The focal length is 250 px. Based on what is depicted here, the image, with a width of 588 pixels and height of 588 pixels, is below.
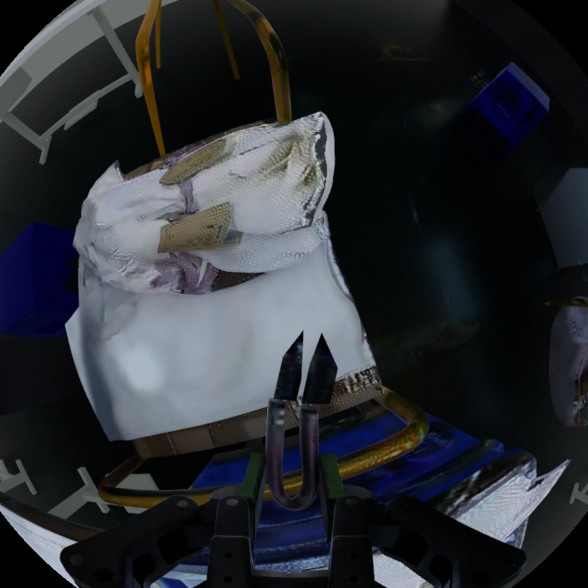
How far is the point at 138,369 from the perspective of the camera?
13.10 inches

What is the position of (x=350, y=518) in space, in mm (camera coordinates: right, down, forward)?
(19, 78, 61)

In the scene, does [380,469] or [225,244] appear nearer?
[380,469]

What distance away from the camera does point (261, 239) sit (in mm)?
326

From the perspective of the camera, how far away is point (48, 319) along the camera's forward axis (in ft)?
1.70

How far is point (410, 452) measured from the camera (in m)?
0.22

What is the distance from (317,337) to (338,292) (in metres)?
0.07

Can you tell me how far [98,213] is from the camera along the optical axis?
0.31m

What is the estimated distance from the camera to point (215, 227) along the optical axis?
0.29 m

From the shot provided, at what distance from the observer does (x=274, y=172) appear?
30.1 centimetres

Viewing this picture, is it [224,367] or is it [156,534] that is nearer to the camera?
[156,534]

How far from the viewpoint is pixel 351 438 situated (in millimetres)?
320

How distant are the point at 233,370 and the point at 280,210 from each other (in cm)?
22.5

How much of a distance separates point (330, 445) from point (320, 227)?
321 millimetres

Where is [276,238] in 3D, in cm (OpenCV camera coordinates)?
(-2.3, -7.5, 33.2)

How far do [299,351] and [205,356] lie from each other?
0.27 m

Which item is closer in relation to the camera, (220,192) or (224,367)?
(220,192)
